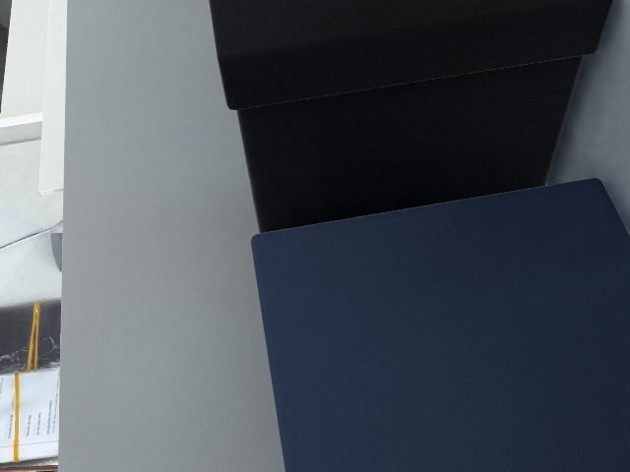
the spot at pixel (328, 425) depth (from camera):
231mm
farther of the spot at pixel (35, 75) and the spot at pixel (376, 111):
the spot at pixel (35, 75)
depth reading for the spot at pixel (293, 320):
254mm
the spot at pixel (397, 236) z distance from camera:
272mm
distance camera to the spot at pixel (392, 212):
278mm
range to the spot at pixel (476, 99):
281mm
